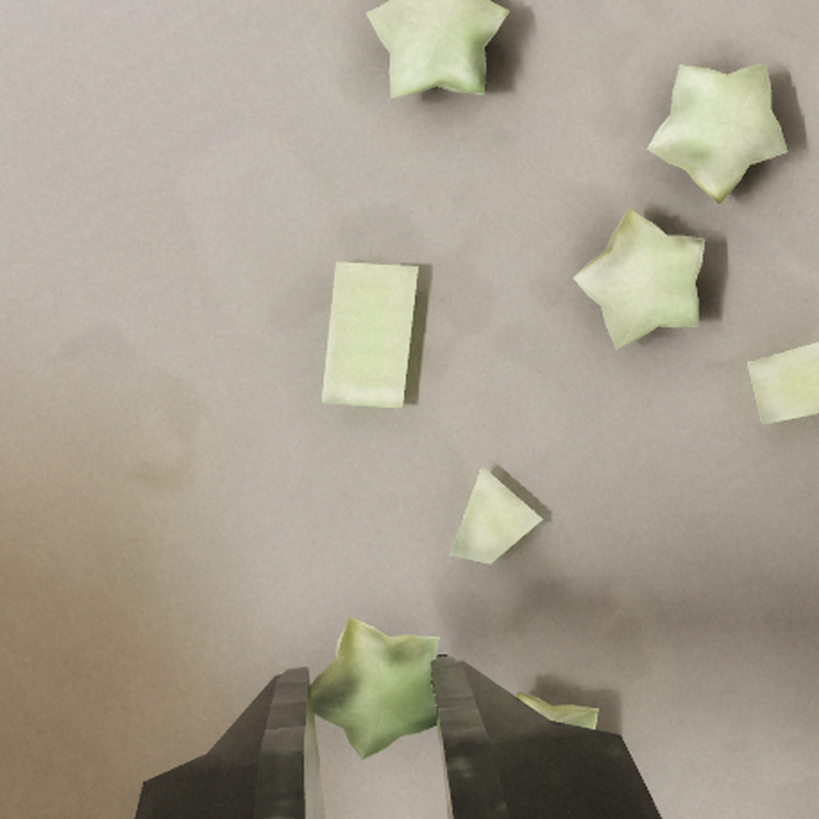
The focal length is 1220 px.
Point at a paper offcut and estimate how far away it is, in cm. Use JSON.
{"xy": [794, 387], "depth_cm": 15.0}
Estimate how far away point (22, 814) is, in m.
0.164
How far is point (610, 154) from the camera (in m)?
0.148
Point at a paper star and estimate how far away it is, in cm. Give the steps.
Location: (388, 701)
Endpoints: (361, 759), (388, 636)
Span in the image = √((388 - 361)² + (759 - 636)²) = 126 px
Actual span ≈ 1.4 cm
Distance from the camera = focal length × actual span / span in the image = 1220 × 1.4 / 126 = 13.6 cm
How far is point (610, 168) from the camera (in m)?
0.148
